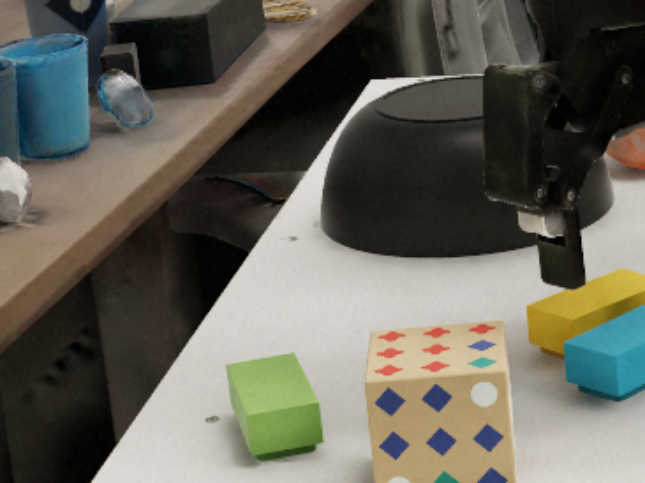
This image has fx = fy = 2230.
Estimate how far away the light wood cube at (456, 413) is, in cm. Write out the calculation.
Real size ≈ 5.8 cm
Endpoints: (368, 421), (512, 409)
Apparent size = √((512 − 368)² + (421 − 409)²) = 144 px
Depth = focal length × real size / apparent size = 2230 × 5.8 / 144 = 89.8 cm
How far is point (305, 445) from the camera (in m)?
0.97
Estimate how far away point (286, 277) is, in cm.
120.4
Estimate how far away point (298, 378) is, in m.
1.00
